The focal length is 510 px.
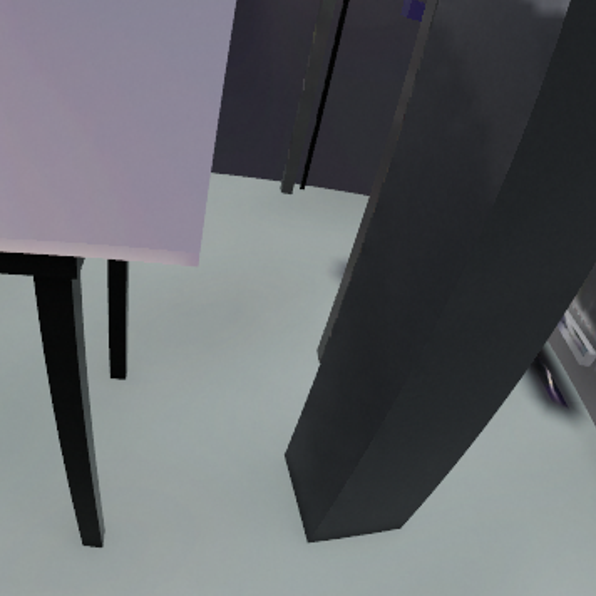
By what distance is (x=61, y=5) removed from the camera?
17.7 centimetres

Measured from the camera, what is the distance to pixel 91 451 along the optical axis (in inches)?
16.23

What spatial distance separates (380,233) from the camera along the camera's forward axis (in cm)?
46.0

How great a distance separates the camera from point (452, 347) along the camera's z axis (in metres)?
0.40

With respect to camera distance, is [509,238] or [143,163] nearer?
[143,163]

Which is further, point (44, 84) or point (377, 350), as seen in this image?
point (377, 350)

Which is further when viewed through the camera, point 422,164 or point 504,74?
point 422,164

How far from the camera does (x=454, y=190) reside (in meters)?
0.35

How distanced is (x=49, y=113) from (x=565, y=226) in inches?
13.56

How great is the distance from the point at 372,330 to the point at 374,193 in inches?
11.38

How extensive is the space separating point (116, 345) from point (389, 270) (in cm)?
43.1

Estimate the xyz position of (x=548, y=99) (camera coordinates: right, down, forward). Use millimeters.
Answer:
(156, -123, 273)

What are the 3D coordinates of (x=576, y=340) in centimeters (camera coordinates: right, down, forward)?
(55.2, 7.1, 90.1)

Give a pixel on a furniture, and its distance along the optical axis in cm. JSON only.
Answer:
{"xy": [62, 369], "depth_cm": 33.2}

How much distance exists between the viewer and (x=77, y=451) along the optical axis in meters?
0.39

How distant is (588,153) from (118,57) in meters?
0.30

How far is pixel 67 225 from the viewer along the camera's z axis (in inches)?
9.60

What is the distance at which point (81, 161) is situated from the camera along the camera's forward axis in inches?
8.81
